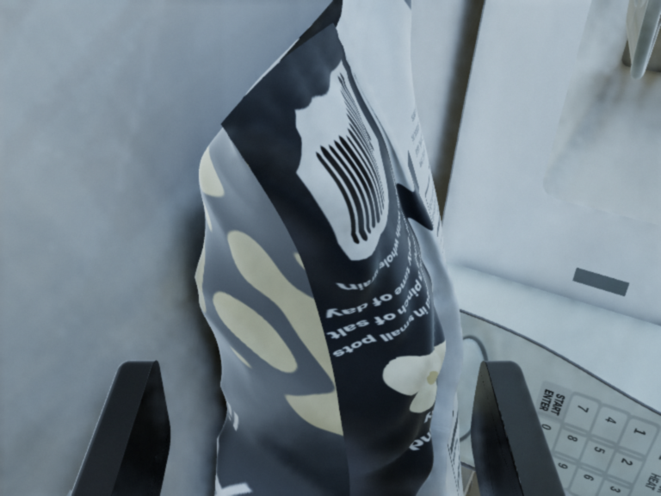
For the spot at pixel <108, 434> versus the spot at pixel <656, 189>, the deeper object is the spot at pixel <656, 189>.
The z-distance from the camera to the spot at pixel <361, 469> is 15 cm.
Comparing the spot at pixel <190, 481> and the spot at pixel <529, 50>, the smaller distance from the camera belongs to the spot at pixel <190, 481>.
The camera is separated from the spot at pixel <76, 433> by 13 cm.
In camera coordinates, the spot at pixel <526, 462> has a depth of 10 cm.
